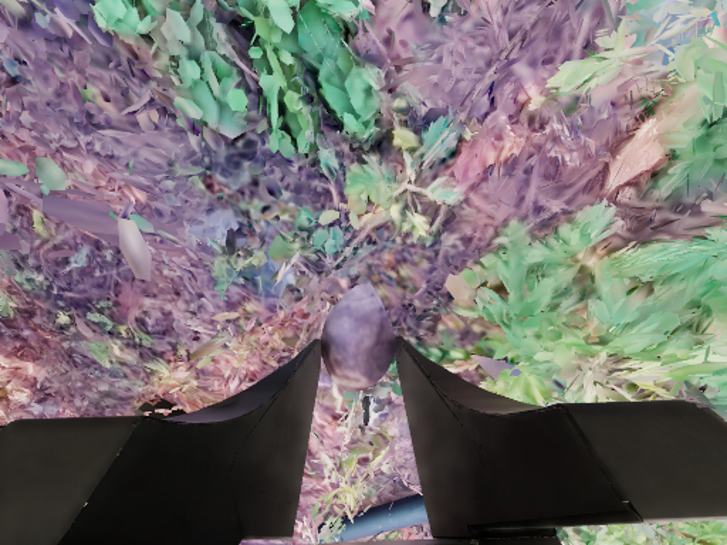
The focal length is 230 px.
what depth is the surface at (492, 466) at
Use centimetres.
4.5 cm

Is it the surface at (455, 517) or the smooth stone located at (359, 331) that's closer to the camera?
the surface at (455, 517)

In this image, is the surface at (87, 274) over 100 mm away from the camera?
yes

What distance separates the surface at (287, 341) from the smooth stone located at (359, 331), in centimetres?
12.4 cm

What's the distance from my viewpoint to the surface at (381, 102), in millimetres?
157 mm

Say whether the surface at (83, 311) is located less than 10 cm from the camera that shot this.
no

